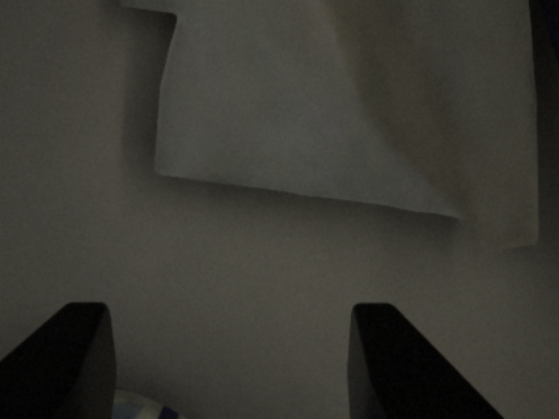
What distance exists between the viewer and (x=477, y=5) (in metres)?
0.222

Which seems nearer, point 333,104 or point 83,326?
point 83,326

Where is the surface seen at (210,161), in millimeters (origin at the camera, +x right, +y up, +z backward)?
(-18, 12, -209)

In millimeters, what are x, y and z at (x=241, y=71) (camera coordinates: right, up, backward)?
(-10, 35, -202)

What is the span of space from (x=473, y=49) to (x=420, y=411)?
17.4 centimetres

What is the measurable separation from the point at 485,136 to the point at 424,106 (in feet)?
0.065

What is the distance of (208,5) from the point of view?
0.660ft

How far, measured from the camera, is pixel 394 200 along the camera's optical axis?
209 mm

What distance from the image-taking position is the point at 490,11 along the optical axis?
0.728 ft

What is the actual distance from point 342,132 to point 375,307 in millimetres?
119

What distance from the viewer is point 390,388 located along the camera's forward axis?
0.218 feet

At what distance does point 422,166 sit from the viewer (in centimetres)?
20.2

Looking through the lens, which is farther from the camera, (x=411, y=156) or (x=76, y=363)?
(x=411, y=156)

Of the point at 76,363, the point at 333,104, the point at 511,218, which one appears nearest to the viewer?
the point at 76,363

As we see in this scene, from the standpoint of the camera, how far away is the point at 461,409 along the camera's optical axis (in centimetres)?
6.4

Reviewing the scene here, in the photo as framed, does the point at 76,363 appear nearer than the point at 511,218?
Yes

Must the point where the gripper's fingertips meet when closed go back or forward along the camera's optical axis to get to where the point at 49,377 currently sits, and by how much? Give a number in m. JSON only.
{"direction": "back", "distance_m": 0.018}

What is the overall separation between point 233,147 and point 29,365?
14.1 centimetres

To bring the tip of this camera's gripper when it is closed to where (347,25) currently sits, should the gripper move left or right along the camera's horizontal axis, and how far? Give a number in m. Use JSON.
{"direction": "right", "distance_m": 0.022}

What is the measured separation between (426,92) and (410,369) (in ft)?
0.519

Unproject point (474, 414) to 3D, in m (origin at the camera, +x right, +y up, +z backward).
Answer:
(0.015, -0.016, -0.063)

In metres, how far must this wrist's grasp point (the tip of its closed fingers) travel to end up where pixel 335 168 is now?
0.121

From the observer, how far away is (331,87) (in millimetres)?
193

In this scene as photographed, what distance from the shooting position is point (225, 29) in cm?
20.0

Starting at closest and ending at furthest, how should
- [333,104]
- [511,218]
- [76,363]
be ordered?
[76,363] → [333,104] → [511,218]

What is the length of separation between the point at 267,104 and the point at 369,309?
128mm

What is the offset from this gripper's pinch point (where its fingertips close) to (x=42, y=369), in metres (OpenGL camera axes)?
(-0.015, 0.001, 0.017)
